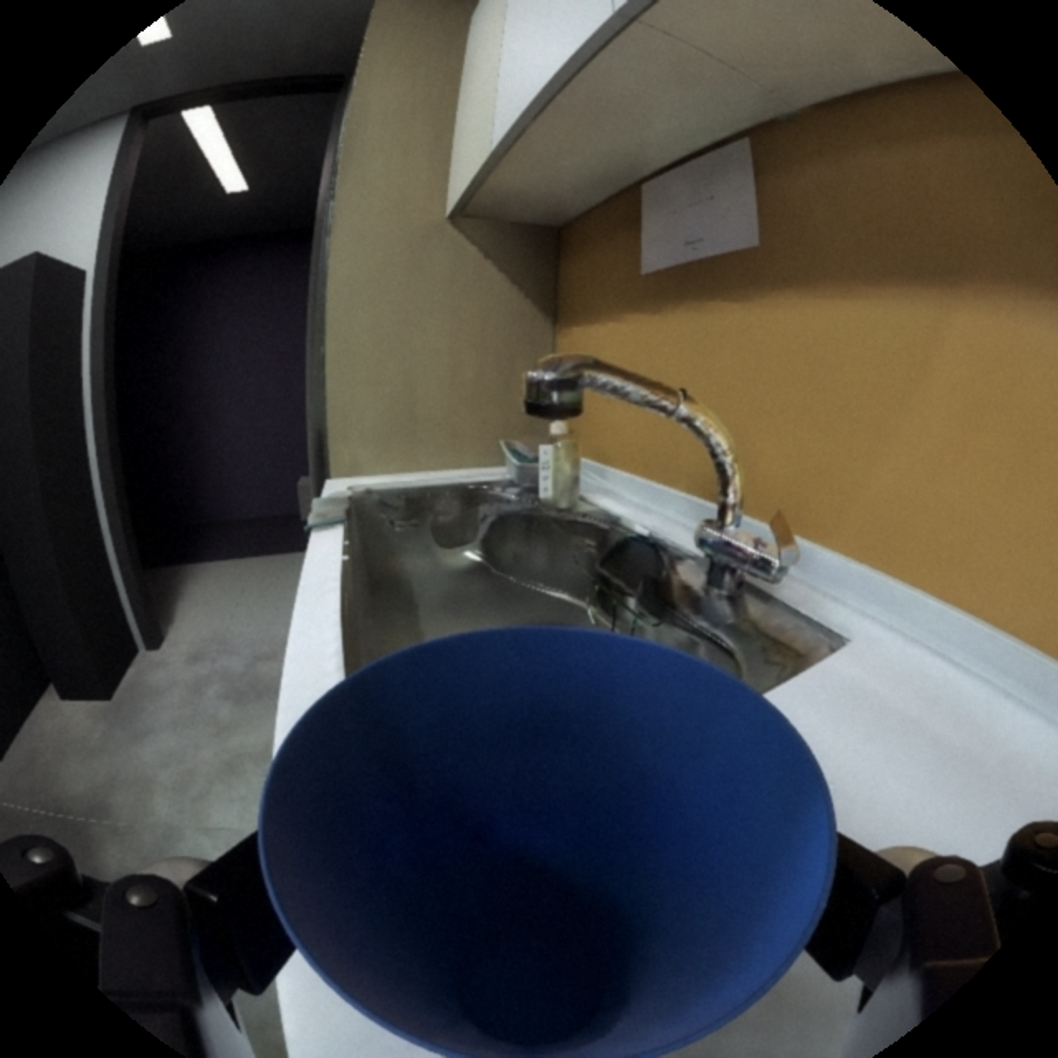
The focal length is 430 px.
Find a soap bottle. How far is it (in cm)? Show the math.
Location: (552, 481)
Endpoints: (560, 441), (560, 507)
Span in the image = 507 − 441 = 66 px
Real span ≈ 12.7 cm
Distance = focal length × real span ÷ span in the image = 430 × 12.7 ÷ 66 = 82.7 cm
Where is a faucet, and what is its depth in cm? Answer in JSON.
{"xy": [574, 371], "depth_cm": 38.5}
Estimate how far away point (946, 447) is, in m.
0.308
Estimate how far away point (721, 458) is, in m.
0.455
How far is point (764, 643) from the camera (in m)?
0.390
